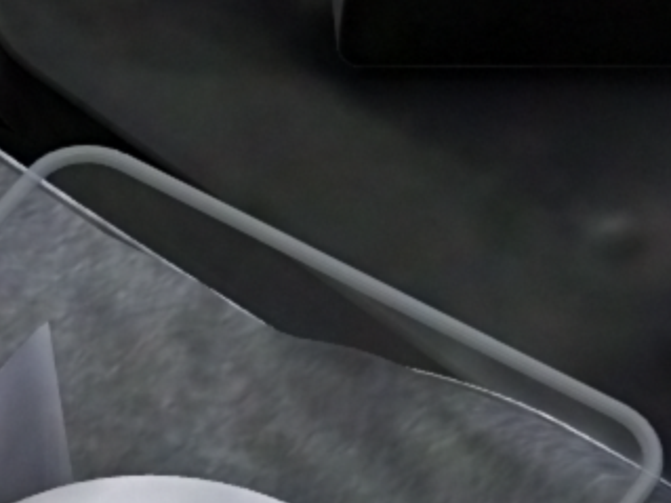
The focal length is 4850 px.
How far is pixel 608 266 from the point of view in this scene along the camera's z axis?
0.80m

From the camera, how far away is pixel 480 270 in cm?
79.8

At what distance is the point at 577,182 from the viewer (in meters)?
0.81

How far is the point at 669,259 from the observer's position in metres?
0.80

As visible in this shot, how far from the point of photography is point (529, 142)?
0.82 metres

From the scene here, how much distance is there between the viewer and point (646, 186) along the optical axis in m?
0.81

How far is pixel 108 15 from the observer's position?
831 millimetres

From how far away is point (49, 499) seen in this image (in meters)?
0.71

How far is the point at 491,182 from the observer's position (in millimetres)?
812
